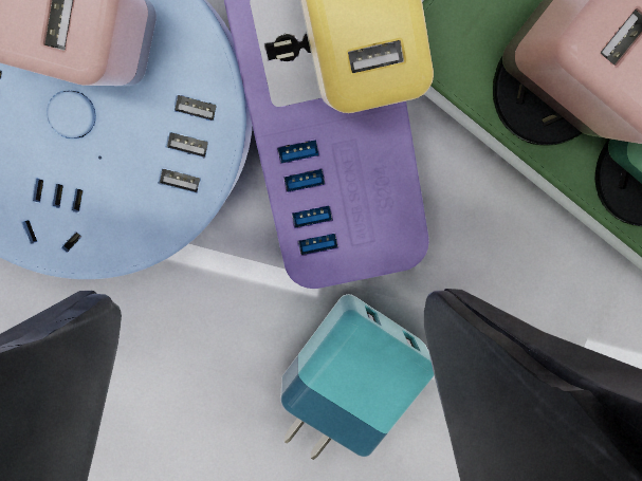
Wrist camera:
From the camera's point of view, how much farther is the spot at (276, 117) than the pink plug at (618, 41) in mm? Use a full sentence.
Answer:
In this image, the spot at (276, 117) is behind the pink plug at (618, 41) by roughly 45 mm.
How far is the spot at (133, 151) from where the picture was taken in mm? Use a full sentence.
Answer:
The distance from the camera to the spot at (133, 151) is 193 mm.
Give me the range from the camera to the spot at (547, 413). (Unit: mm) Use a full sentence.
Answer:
Along the camera's viewing axis, the spot at (547, 413) is 91 mm out.
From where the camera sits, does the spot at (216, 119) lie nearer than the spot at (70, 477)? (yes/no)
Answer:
no
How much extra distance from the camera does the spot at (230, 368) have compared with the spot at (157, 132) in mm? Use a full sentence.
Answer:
From the camera, the spot at (230, 368) is more distant than the spot at (157, 132) by 54 mm.
